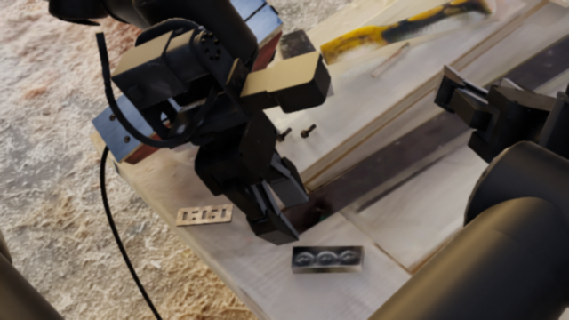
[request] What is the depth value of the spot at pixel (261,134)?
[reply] 32.7 inches.
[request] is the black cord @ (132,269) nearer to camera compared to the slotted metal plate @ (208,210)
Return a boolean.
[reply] False
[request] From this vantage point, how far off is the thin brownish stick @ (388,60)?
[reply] 44.1 inches.
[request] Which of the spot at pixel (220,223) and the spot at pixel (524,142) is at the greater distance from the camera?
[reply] The spot at pixel (220,223).
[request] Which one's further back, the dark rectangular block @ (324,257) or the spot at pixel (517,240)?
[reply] The dark rectangular block @ (324,257).
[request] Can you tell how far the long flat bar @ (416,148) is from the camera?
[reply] 39.8 inches.
